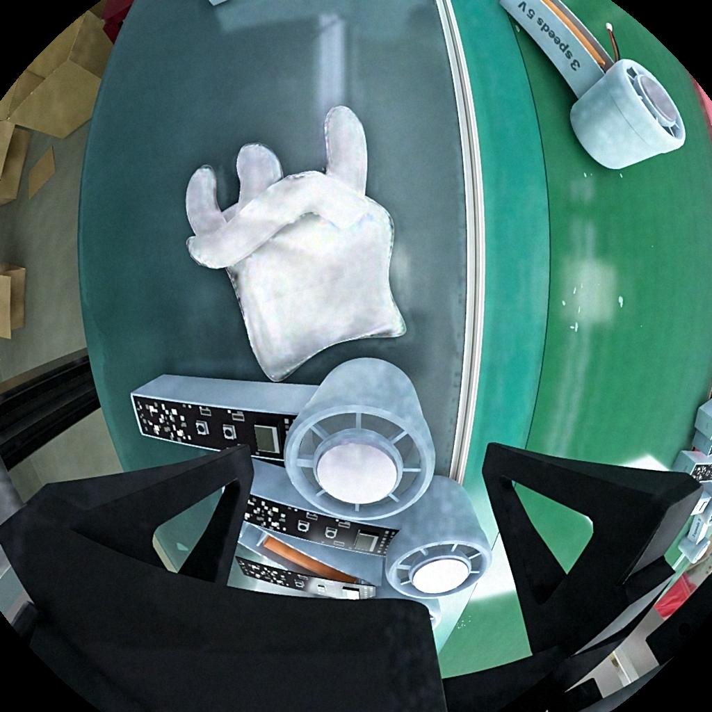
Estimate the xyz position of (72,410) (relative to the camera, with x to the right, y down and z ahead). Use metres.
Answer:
(-0.472, 0.091, 0.339)

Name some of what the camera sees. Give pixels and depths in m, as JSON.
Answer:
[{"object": "white cloth glove", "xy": [329, 238], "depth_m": 0.128}, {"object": "light blue handheld fan", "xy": [356, 444], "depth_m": 0.098}]

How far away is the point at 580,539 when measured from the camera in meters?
0.212

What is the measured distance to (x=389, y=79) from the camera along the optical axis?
11.6cm

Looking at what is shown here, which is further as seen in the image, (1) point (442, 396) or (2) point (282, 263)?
(1) point (442, 396)

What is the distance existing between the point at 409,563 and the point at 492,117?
0.246 m

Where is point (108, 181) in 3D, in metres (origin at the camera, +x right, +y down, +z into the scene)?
(-0.161, -0.114, 0.126)

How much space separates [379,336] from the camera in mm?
153

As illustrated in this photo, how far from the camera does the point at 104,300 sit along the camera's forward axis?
14.7 cm

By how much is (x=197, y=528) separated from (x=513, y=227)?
30.7cm

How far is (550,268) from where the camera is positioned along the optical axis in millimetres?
144

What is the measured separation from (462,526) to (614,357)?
0.521 ft

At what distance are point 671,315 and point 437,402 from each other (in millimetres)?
225

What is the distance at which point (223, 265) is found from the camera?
124mm

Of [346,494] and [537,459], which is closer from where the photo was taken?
[537,459]

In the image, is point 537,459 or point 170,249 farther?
point 170,249

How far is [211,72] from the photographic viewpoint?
11.0 centimetres

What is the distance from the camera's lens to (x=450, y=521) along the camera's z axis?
130 mm
